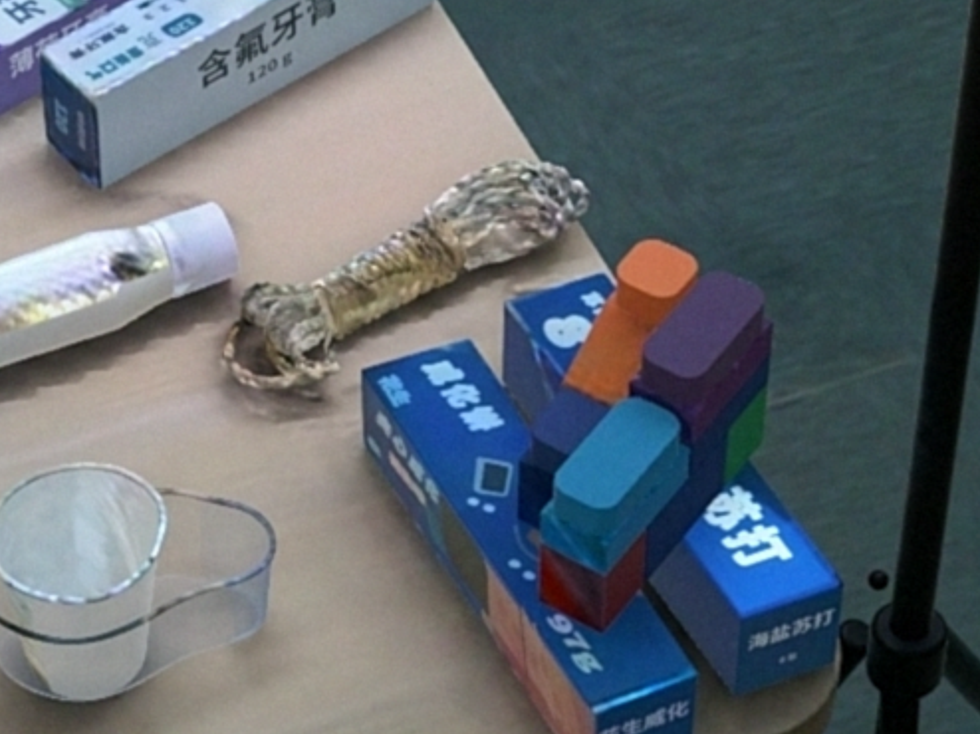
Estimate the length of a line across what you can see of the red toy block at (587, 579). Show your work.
Physical size ≈ 4.4 cm
Edge pixels: (539, 577), (642, 582)
Size in pixels = √((642 − 539)² + (582 − 577)²) = 103 px
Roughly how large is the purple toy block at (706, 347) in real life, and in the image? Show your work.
Physical size ≈ 6.6 cm
Edge pixels: (657, 406), (758, 287)
Size in pixels = √((758 − 657)² + (406 − 287)²) = 156 px
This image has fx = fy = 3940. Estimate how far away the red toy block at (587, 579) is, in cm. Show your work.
Depth = focal length × physical size / size in pixels = 3940 × 4.4 / 103 = 168.3 cm
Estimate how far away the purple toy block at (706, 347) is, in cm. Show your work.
Depth = focal length × physical size / size in pixels = 3940 × 6.6 / 156 = 166.7 cm
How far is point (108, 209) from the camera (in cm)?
185.9
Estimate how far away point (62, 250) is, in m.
1.778
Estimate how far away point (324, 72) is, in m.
1.920
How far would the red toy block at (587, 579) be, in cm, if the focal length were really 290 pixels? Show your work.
Depth = focal length × physical size / size in pixels = 290 × 4.4 / 103 = 12.4 cm
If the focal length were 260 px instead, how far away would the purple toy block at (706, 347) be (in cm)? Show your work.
Depth = focal length × physical size / size in pixels = 260 × 6.6 / 156 = 11.0 cm
